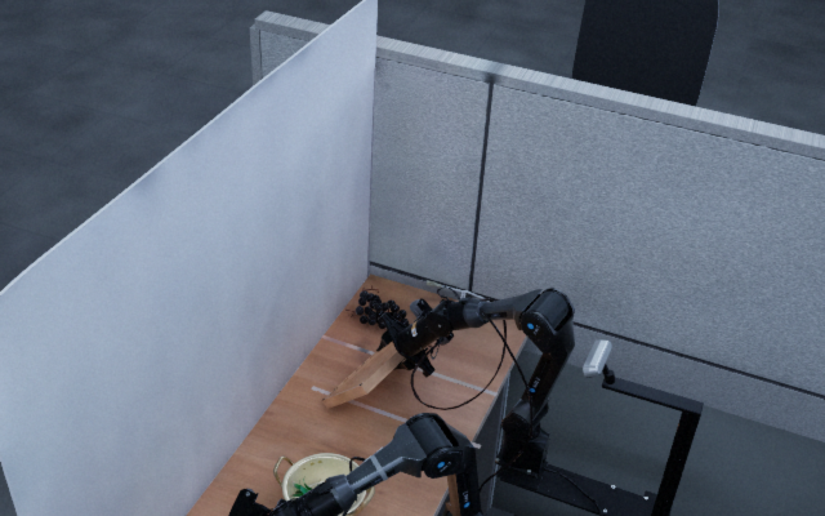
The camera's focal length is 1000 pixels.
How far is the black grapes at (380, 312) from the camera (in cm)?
251.6
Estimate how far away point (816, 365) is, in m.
2.227
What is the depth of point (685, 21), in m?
3.407
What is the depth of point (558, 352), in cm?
186.5
